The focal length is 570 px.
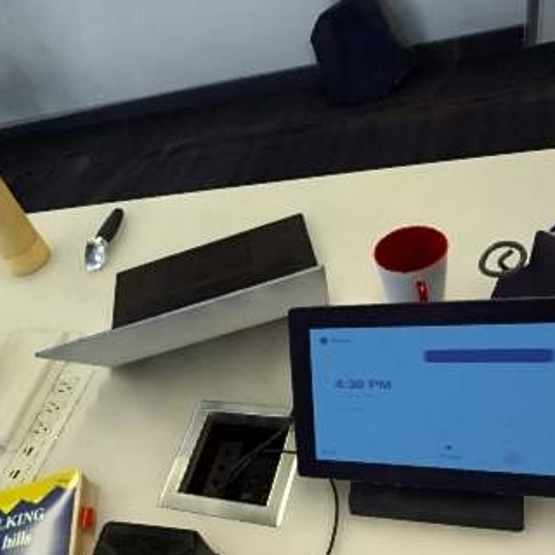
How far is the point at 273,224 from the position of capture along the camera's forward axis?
1003 mm

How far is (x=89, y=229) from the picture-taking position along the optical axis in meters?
1.191

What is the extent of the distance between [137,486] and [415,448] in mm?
352

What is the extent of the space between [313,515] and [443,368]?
218mm

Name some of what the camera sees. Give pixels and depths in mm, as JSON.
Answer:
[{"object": "white rectangular slab", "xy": [14, 384], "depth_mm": 866}]

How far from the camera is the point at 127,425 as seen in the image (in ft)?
2.500

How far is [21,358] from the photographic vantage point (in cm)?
91.0

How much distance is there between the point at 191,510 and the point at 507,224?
594mm

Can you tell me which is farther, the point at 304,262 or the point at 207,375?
the point at 304,262

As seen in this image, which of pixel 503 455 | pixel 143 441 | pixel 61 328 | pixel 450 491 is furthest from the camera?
pixel 61 328

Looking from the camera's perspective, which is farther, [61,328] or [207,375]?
[61,328]

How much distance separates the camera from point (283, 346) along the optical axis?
0.803 m

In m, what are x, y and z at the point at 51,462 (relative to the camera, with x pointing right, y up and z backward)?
(-0.317, -0.258, -0.746)

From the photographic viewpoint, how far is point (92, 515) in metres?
0.635

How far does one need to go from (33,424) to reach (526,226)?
76.5 cm

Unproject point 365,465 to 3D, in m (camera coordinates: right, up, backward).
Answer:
(0.086, -0.189, -0.559)

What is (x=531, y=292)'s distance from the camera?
64.9cm

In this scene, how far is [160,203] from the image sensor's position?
118.8 cm
